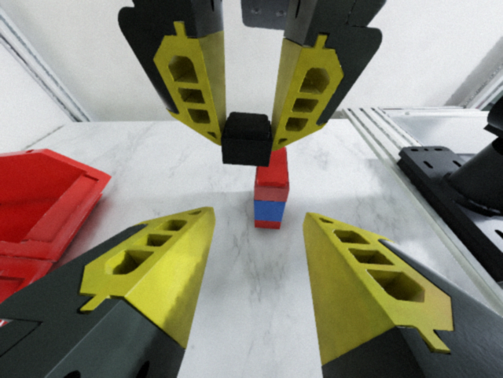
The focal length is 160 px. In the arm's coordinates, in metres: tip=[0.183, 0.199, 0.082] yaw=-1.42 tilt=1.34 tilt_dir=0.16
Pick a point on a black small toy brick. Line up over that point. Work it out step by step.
Black small toy brick: pixel (242, 148)
Spot straight below the gripper: (258, 259)
Offset right in the picture: about -0.012 m
Offset up in the picture: about 0.028 m
Picture right, in the arm's axes = (cos(yaw), sin(yaw)) = (cos(-1.42), sin(-1.42)) = (0.150, -0.989)
Picture up, in the arm's axes = (-sin(yaw), cos(yaw)) = (0.989, 0.150)
Move = offset right * picture right + offset up * picture up = -0.012 * (0.150, -0.989) + 0.028 * (0.989, 0.150) = (0.026, 0.016) m
New position = tip + move = (0.183, 0.199) + (0.026, 0.016) = (0.209, 0.215) m
Distance to move = sqrt(0.026^2 + 0.016^2) = 0.031 m
Lined up before the move (within 0.02 m)? 0.031 >= 0.02, so no
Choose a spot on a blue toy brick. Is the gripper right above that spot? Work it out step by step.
Blue toy brick: pixel (265, 211)
Spot straight below the gripper: (258, 259)
Offset right in the picture: about 0.006 m
Offset up in the picture: about 0.039 m
Picture right, in the arm's axes = (cos(yaw), sin(yaw)) = (cos(-1.42), sin(-1.42)) = (0.150, -0.989)
Picture up, in the arm's axes = (-sin(yaw), cos(yaw)) = (0.989, 0.150)
Move = offset right * picture right + offset up * picture up = 0.006 * (0.150, -0.989) + 0.039 * (0.989, 0.150) = (0.039, 0.000) m
New position = tip + move = (0.183, 0.199) + (0.039, 0.000) = (0.222, 0.199) m
Distance to move = sqrt(0.039^2 + 0.000^2) = 0.039 m
Lined up (within 0.02 m)? 0.039 >= 0.02, so no
